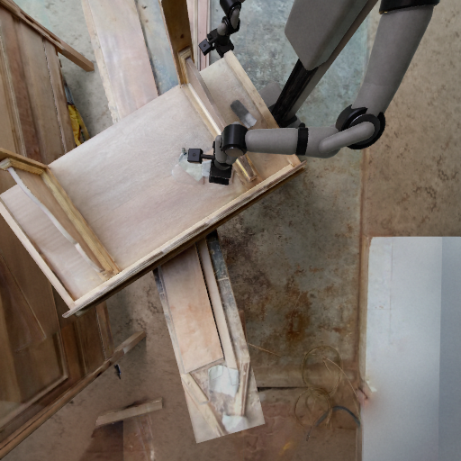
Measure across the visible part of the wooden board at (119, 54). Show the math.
Actual size ≈ 16.0 cm
Opposite edges: (104, 59), (146, 48)
Size in the image = √((146 − 104)² + (59 − 48)²) = 43 px
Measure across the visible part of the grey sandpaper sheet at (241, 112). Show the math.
Actual size ≈ 11.6 cm
Opposite edges: (233, 101), (252, 126)
Size in the image = √((252 − 233)² + (126 − 101)²) = 31 px
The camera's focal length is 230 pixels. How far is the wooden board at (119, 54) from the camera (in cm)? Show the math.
Depth = focal length × actual size / size in the image = 230 × 16.0 / 43 = 85.6 cm
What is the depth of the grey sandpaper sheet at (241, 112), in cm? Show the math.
Depth = focal length × actual size / size in the image = 230 × 11.6 / 31 = 86.1 cm
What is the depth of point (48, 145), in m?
1.204
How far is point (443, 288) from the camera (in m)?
1.726
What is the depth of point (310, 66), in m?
0.763
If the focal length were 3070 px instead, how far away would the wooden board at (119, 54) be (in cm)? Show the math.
Depth = focal length × actual size / size in the image = 3070 × 16.0 / 43 = 1142.3 cm
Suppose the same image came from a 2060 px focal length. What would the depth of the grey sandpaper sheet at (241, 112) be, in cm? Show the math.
Depth = focal length × actual size / size in the image = 2060 × 11.6 / 31 = 770.8 cm
